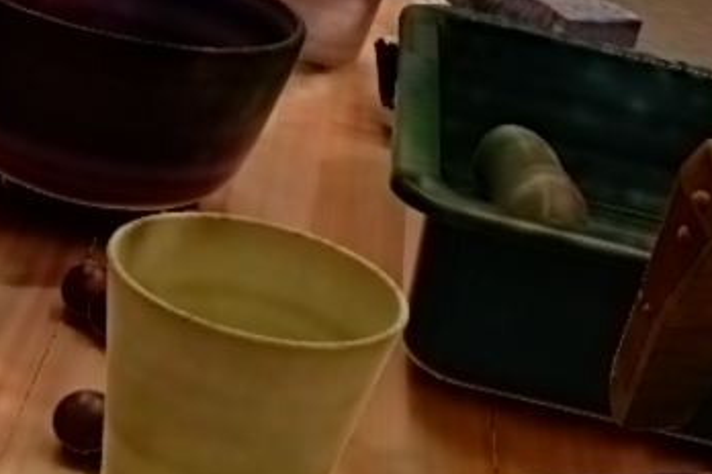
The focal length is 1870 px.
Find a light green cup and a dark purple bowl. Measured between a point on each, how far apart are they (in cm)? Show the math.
Light green cup: at (197, 358), depth ≈ 43.8 cm
Dark purple bowl: at (78, 125), depth ≈ 65.3 cm
Offset in the image plane ≈ 9.4 cm
Depth offset = 65.3 − 43.8 = 21.5 cm
Straight-line distance = √(offset in the image plane² + depth offset²) = √(9.4² + 21.5²) = 23.5 cm
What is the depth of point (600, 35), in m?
1.059
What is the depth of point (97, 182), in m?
0.668
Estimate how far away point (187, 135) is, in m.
0.664
